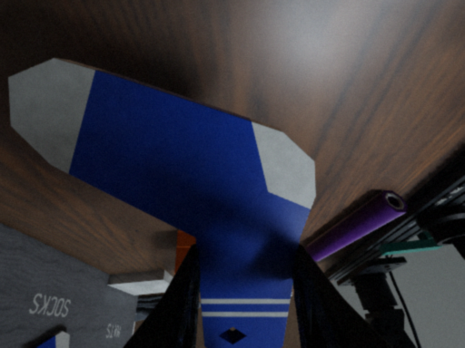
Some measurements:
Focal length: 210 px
[INFO] fingertip-to-purple cylinder located at (329, 240) lateral offset: 0.14 metres right
[INFO] the purple cylinder located at (329, 240) depth along approach from the fingertips: 0.13 metres
